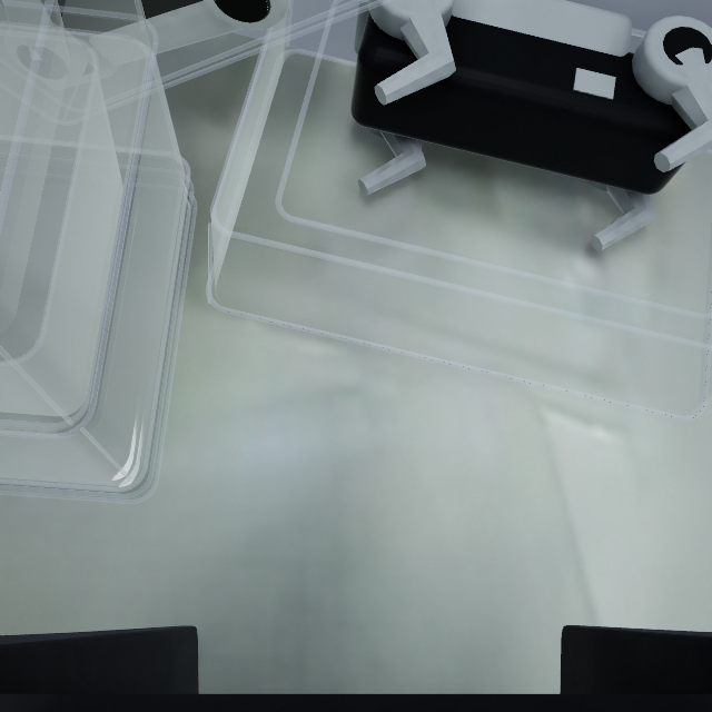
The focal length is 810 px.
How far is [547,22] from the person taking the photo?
242mm

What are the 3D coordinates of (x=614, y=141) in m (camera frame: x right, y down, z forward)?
(0.078, -0.065, 0.244)

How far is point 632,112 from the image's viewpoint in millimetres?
235

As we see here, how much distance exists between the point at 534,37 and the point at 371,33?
4.9cm

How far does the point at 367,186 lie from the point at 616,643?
194 millimetres

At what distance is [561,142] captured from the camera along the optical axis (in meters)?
0.250

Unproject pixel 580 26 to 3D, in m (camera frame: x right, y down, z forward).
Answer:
(0.068, -0.099, 0.243)

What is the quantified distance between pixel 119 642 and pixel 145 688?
0.038 ft

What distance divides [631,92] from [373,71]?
76 millimetres

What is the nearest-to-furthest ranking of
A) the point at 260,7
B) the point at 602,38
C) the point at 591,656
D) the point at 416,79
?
the point at 591,656, the point at 260,7, the point at 416,79, the point at 602,38

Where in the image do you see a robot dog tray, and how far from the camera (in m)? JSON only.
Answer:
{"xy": [329, 275], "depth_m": 0.223}

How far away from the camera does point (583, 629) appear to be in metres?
0.108

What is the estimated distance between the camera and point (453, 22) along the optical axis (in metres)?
0.240

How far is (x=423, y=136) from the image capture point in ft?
0.858

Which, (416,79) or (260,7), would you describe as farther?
(416,79)

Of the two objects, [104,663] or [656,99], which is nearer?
[104,663]

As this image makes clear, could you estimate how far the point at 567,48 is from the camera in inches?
9.46

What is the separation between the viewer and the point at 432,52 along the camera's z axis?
0.223 meters
